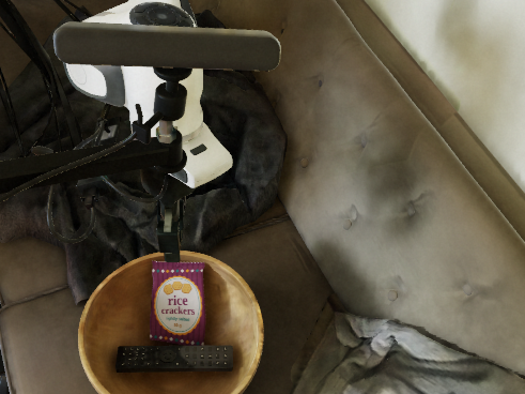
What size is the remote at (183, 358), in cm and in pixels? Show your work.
True size: about 18.4 cm
Edges: (116, 359), (232, 358)
Apparent size = sqrt((232 - 116)^2 + (359 - 358)^2) = 116 px
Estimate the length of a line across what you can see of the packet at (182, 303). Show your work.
True size: about 8.8 cm
Edges: (151, 302), (205, 304)
Apparent size = sqrt((205 - 151)^2 + (304 - 302)^2) = 54 px
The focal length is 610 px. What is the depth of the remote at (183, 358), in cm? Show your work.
Distance = focal length * true size / apparent size = 610 * 18.4 / 116 = 96.8 cm
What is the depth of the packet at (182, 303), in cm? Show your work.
Distance = focal length * true size / apparent size = 610 * 8.8 / 54 = 99.4 cm
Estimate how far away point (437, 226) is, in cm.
96.5
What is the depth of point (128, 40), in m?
0.46
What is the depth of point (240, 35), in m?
0.47
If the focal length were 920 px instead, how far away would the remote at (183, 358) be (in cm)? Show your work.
Distance = focal length * true size / apparent size = 920 * 18.4 / 116 = 145.9 cm
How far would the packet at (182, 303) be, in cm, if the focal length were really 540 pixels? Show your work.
Distance = focal length * true size / apparent size = 540 * 8.8 / 54 = 88.0 cm
